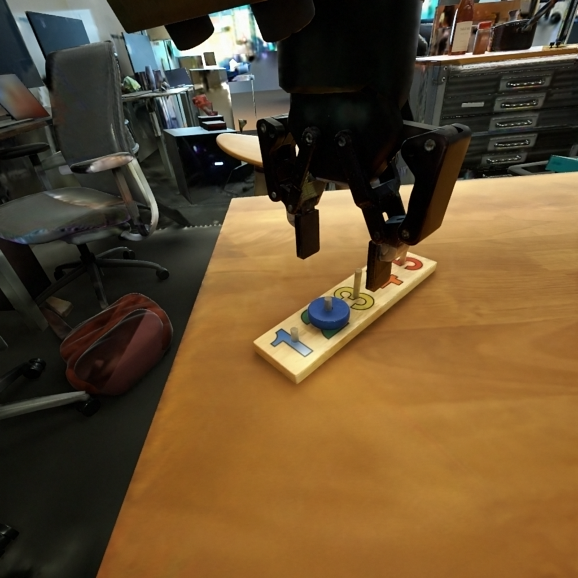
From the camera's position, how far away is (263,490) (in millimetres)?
193

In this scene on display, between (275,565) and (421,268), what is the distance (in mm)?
286

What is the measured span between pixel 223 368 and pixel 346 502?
0.442ft

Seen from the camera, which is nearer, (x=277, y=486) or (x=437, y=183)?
(x=437, y=183)

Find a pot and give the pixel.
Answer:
(504, 38)

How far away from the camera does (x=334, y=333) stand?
279mm

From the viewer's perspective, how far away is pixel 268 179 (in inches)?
9.91

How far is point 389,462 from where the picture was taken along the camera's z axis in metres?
0.201

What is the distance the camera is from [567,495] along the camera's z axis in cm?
17.9

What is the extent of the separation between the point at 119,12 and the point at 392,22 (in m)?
0.122

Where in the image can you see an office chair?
(91, 122)

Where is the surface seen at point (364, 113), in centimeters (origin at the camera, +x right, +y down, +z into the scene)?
(4.0, -9.3, 17.2)

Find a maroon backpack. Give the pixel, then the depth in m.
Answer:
[109, 342], 1.196 m

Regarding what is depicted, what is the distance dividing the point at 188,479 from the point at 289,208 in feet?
0.637

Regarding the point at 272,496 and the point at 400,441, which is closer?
the point at 272,496

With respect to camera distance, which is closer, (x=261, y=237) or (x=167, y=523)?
(x=167, y=523)

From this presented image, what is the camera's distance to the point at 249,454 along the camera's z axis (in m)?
0.211

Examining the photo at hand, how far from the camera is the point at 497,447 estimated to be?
0.665 feet

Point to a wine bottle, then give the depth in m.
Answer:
[460, 43], 1.449 m

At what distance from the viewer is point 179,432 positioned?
0.227 metres

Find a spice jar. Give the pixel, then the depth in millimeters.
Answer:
(478, 46), 1362 millimeters

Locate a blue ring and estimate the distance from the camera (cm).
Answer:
(314, 310), 28.9 cm

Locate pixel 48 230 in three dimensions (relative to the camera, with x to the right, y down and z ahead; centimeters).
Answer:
(-95.6, -23.5, 130.0)
